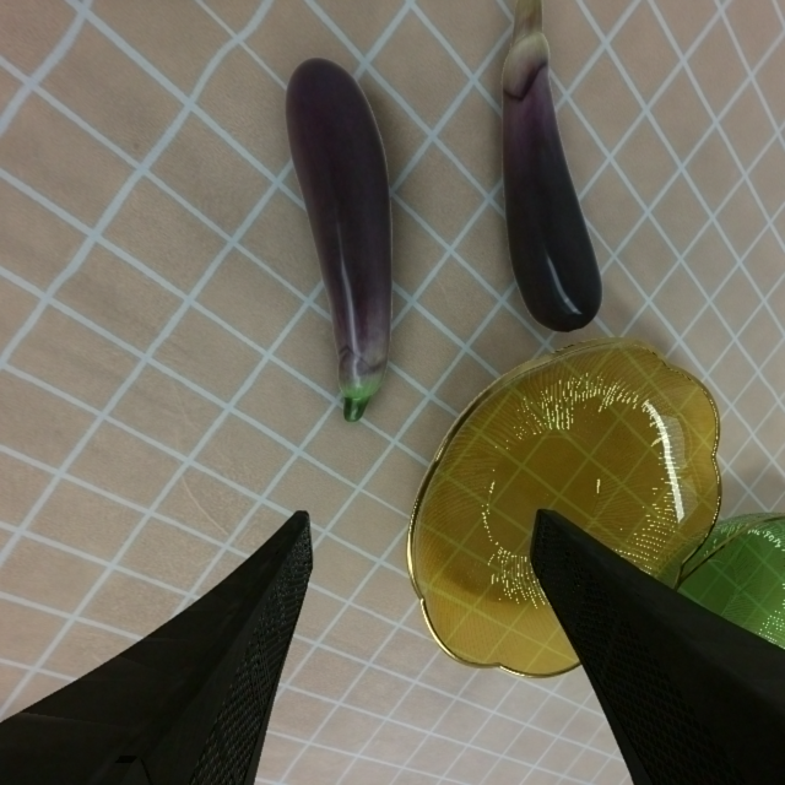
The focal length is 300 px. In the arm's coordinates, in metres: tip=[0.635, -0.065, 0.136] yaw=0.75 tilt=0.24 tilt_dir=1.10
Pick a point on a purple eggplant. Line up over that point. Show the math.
Purple eggplant: at (336, 130)
Where the gripper would land: (375, 438)
Offset right in the image ≈ -0.022 m
Offset up in the image ≈ 0.151 m
Image right, in the arm's axes = (cos(yaw), sin(yaw)) = (cos(0.75), sin(0.75)) = (0.732, 0.682)
Image up, in the arm's axes = (-sin(yaw), cos(yaw)) = (-0.682, 0.732)
Move = offset right × image right + offset up × image up = -0.022 × (0.732, 0.682) + 0.151 × (-0.682, 0.732) = (-0.119, 0.096) m
New position = tip + move = (0.635, -0.065) + (-0.119, 0.096) = (0.516, 0.031) m
Length of the move = √((-0.119)² + 0.096²) = 0.153 m
Lined up before moving (within 0.02 m)? 0.153 ≥ 0.02, so no
